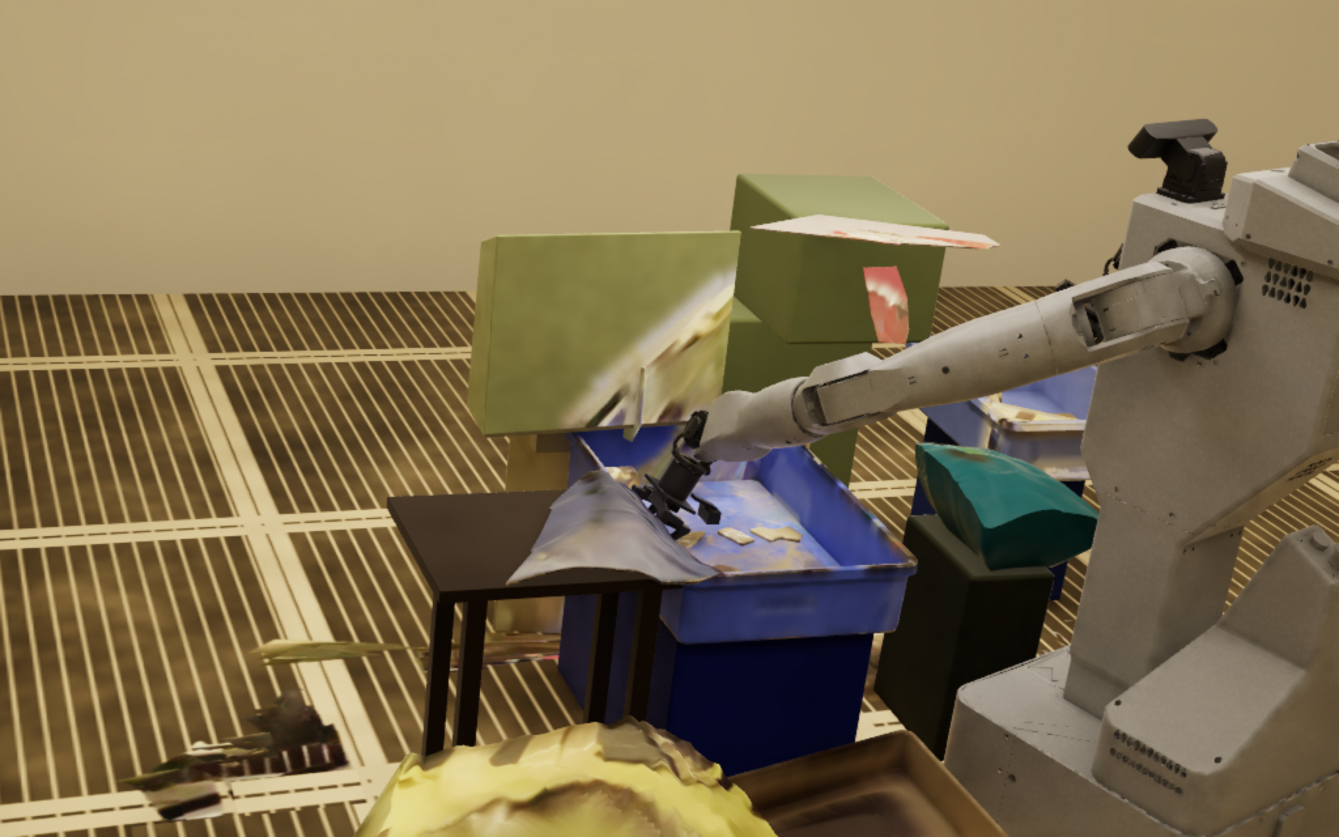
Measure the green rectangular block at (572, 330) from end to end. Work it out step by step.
Actual size ≈ 45.9 cm
Opposite edges: (473, 325), (728, 339)
Size in pixels = √((728 - 473)² + (339 - 325)²) = 255 px
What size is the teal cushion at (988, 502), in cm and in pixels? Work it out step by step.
Actual size ≈ 34.8 cm
Opposite edges: (915, 455), (1073, 557)
Size in pixels = √((1073 - 915)² + (557 - 455)²) = 188 px
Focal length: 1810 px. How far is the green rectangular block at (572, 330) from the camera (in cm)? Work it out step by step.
Depth = focal length · actual size / size in pixels = 1810 · 45.9 / 255 = 325.8 cm
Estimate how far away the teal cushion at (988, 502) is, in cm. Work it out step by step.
Depth = focal length · actual size / size in pixels = 1810 · 34.8 / 188 = 335.0 cm
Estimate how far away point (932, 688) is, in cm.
324.3
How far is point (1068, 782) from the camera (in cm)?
280.6
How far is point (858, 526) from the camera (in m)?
3.063
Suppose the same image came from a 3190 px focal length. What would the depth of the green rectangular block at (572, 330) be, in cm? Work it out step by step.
Depth = focal length · actual size / size in pixels = 3190 · 45.9 / 255 = 574.2 cm
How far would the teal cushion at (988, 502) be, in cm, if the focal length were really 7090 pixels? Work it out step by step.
Depth = focal length · actual size / size in pixels = 7090 · 34.8 / 188 = 1312.4 cm
